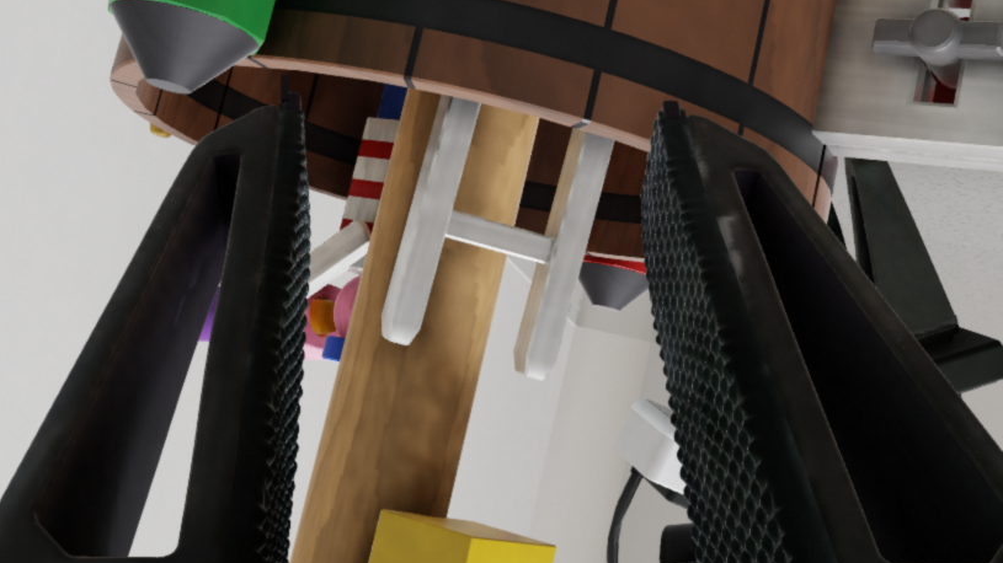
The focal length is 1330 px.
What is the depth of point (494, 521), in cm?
175.2
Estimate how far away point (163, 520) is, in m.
0.79
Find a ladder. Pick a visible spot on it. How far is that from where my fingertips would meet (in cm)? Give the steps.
Where the fingertips would meet: at (475, 166), depth ≈ 12.2 cm
Ladder: at (449, 134), depth ≈ 16.4 cm
Forward = object depth − fingertip depth = 16.4 − 12.2 = 4.2 cm
Right of the fingertips ≈ 0.0 cm
Down from the fingertips ≈ -0.5 cm
Distance = √(forward² + right² + down²) = √(4.2² + 0.0² + (-0.5)²) = 4.2 cm
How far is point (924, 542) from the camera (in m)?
0.09
